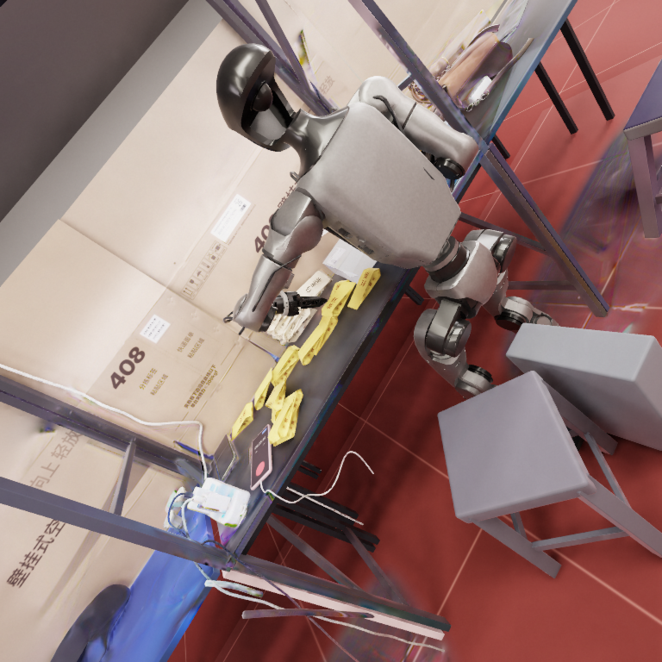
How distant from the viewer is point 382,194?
601mm

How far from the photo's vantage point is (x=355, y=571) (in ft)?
4.531

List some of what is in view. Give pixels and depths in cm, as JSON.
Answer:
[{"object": "stool", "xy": [506, 452], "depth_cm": 74.0}, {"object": "yellow sachet", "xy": [329, 308], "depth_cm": 95.4}, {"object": "brown handbag", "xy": [486, 59], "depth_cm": 98.8}]

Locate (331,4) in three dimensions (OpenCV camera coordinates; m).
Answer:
(0.001, -1.063, 1.122)

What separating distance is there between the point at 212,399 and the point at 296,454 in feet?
1.391

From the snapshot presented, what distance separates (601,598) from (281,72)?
5.311 feet

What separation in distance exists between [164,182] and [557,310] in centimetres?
143.9

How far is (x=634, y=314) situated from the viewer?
3.688 feet

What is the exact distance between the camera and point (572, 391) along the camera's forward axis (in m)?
0.871

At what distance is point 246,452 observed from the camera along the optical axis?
3.026 feet

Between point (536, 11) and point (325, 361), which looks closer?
point (325, 361)

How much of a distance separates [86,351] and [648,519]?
1.474 m

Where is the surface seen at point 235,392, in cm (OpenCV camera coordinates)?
(-29.9, 19.3, 108.0)

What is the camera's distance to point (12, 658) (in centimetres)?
91.0

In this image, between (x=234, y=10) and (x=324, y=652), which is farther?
(x=324, y=652)

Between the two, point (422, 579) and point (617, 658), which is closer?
point (617, 658)

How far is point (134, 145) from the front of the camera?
91.0 cm

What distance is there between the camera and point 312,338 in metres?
0.955
